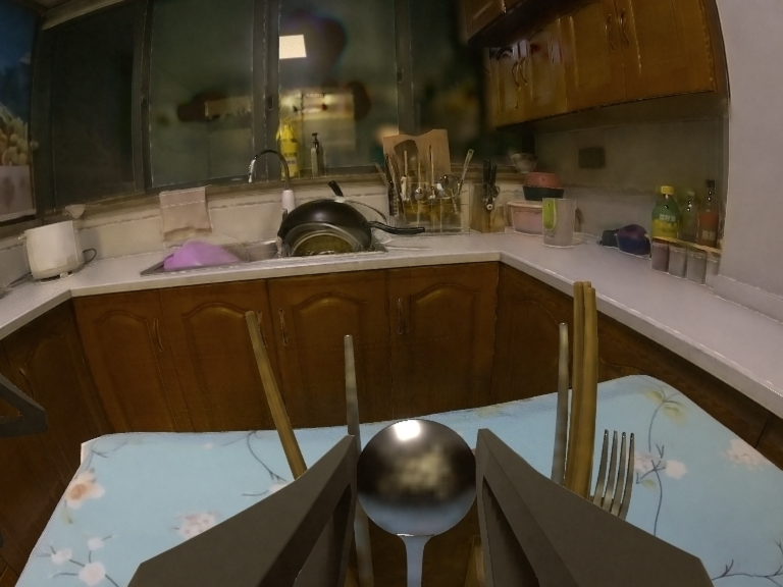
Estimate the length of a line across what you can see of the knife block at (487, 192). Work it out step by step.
Actual size ≈ 31.2 cm
Opposite edges: (487, 158), (487, 233)
Apparent size = 233 - 158 = 75 px
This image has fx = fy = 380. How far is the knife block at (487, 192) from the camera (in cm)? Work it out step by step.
Depth = focal length · actual size / apparent size = 380 · 31.2 / 75 = 158.1 cm
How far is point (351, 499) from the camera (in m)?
0.10
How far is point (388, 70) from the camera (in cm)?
163.8
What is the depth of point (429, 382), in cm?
127.3
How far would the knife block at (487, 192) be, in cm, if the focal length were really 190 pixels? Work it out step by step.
Depth = focal length · actual size / apparent size = 190 · 31.2 / 75 = 79.0 cm
